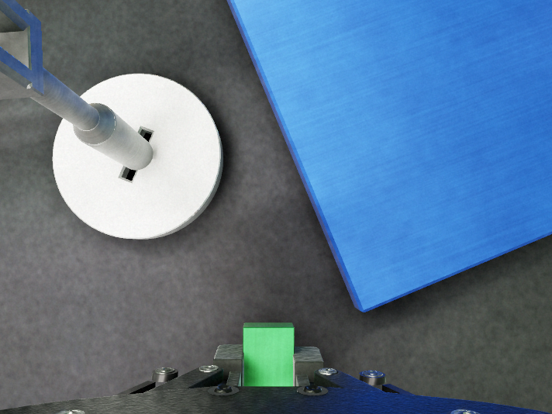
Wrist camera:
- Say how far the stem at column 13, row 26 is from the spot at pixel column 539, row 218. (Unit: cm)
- 15.2cm
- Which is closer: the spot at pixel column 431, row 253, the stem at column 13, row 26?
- the stem at column 13, row 26
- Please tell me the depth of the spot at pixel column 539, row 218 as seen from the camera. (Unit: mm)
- 150mm
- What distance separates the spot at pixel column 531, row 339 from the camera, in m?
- 0.160m
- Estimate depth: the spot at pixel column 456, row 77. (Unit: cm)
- 15.3cm
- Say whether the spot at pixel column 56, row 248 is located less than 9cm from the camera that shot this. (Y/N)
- N
